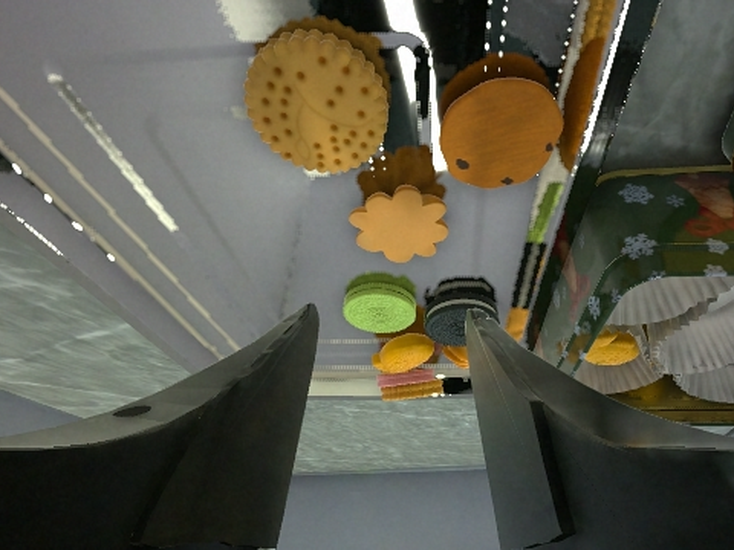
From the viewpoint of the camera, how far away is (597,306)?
0.146 meters

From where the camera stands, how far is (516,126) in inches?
5.02

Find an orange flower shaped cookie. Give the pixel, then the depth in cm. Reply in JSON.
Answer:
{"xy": [419, 217], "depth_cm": 16.1}

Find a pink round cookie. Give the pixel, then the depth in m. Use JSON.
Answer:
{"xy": [419, 378], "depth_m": 0.276}

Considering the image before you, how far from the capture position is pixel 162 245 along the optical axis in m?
0.215

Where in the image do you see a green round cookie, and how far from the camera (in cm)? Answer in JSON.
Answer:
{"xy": [393, 312], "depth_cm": 23.2}

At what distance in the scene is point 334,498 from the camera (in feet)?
2.106

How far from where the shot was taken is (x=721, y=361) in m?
0.204

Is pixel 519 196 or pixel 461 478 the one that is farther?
pixel 461 478

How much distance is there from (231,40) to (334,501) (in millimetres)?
675

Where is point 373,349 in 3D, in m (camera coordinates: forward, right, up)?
(0.292, 0.007, -0.056)

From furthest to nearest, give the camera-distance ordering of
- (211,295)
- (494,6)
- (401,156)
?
(211,295), (401,156), (494,6)

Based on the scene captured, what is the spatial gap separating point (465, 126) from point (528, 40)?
0.032 meters

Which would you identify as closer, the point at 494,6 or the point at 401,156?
the point at 494,6

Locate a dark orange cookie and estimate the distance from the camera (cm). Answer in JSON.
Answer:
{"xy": [500, 115], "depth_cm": 12.6}

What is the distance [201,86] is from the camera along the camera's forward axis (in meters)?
0.144

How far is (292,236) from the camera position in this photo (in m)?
0.200

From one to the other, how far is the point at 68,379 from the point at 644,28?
474 mm

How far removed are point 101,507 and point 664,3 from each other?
0.173 meters

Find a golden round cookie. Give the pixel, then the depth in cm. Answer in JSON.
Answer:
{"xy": [305, 107], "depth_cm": 13.3}

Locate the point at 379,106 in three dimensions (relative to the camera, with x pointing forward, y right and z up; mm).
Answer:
(129, 5, 56)

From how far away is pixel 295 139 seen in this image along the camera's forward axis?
143 mm
